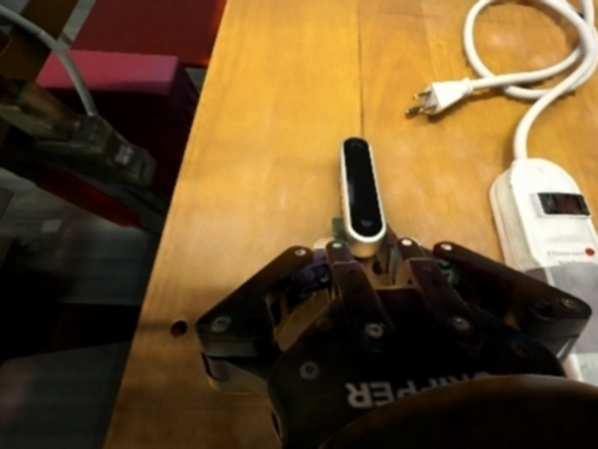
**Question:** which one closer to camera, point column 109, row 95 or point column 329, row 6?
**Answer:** Point column 329, row 6

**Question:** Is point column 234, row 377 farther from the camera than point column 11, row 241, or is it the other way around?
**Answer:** Point column 11, row 241

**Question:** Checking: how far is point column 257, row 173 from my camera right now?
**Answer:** 19.3 centimeters

